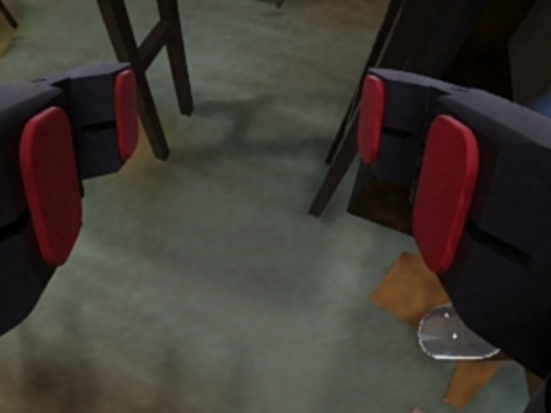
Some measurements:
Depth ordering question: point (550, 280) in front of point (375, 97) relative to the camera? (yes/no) Yes
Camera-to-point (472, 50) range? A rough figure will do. 45 centimetres
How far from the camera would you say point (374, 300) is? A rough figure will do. 99 centimetres
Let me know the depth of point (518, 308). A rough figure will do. 6 centimetres
